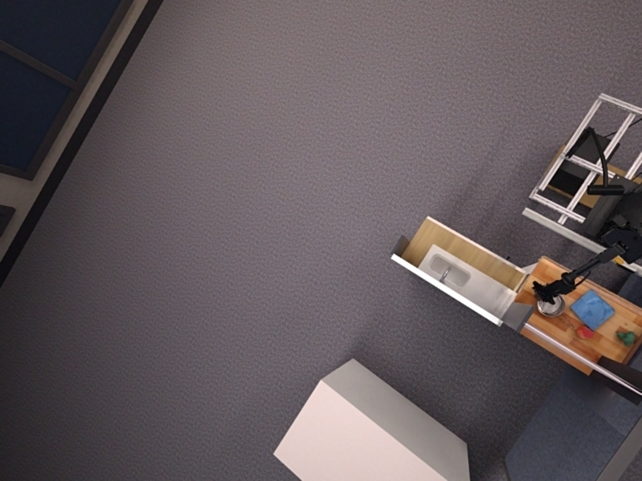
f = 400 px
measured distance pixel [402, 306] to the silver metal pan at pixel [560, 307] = 89 centimetres
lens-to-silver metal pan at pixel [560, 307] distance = 149 centimetres
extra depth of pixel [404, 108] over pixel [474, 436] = 33 centimetres
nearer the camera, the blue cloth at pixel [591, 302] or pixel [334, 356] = the blue cloth at pixel [591, 302]
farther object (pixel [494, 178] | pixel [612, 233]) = pixel [494, 178]
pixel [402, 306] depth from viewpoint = 226 centimetres
